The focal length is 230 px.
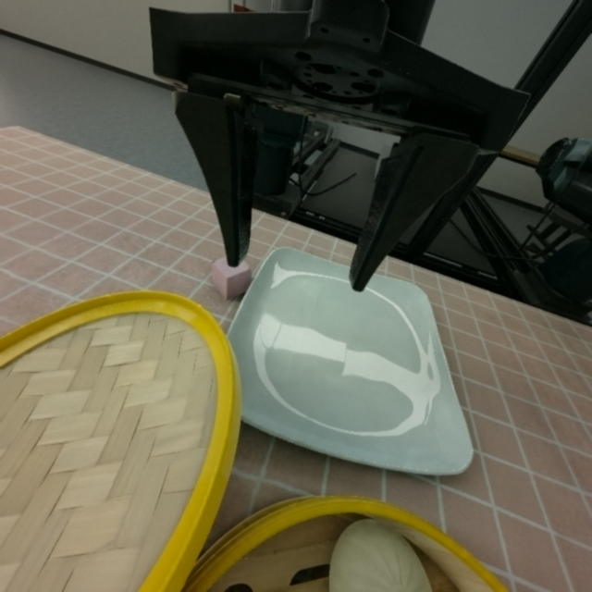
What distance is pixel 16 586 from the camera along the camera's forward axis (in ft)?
0.33

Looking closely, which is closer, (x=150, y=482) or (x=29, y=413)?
(x=150, y=482)

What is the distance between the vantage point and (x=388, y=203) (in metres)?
0.10

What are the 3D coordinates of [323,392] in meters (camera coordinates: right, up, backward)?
(0.026, -0.092, -0.219)

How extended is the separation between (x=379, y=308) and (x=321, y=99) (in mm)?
250

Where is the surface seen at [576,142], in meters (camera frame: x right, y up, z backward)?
(0.574, 0.313, -0.470)

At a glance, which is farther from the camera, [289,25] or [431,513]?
[431,513]

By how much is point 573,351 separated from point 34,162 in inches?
36.17

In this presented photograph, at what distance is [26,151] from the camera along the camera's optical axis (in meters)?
0.41

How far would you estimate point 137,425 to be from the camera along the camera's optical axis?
147mm

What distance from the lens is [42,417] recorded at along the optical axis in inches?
6.22

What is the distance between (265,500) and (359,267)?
176mm

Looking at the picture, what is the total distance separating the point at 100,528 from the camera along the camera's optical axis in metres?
0.11

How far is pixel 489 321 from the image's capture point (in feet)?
1.17

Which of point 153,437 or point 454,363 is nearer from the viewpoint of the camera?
point 153,437

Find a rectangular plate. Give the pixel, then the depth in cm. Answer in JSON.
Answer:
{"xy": [371, 375], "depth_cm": 24.2}

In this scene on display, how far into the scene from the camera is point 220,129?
8.6 centimetres

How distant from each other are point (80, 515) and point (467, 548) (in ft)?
0.83
